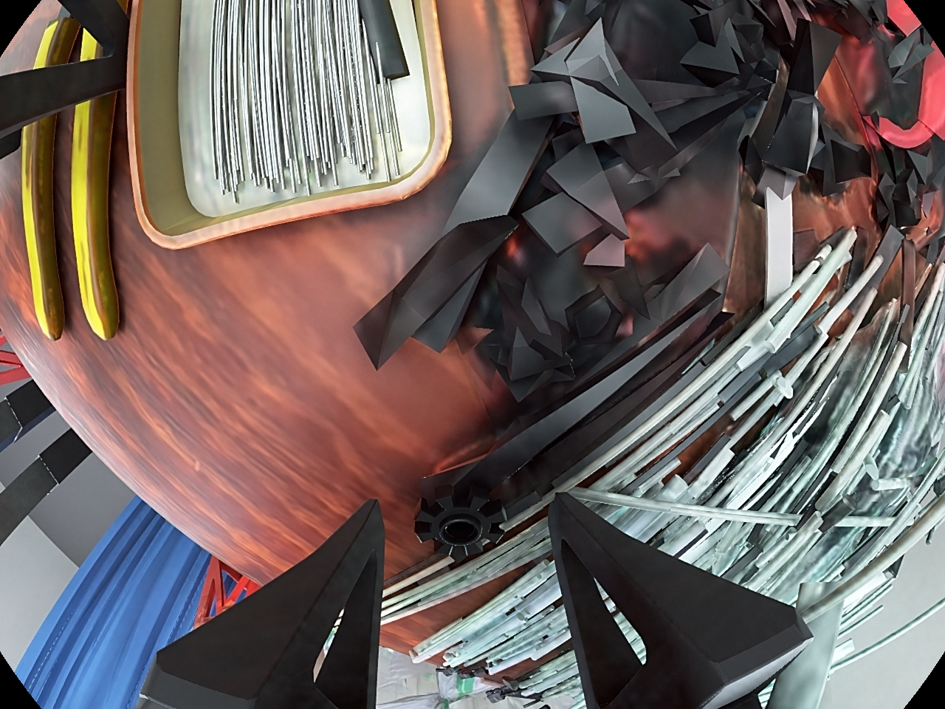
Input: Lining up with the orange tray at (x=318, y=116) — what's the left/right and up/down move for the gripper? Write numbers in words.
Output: Left by three centimetres and up by ten centimetres
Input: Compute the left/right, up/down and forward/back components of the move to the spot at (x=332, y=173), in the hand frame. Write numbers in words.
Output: Left by three centimetres, up by nine centimetres and forward by one centimetre
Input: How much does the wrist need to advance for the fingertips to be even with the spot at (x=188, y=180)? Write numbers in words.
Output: One centimetre
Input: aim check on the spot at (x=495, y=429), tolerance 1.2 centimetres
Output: No
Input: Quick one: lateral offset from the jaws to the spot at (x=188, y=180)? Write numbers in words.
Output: Left by seven centimetres
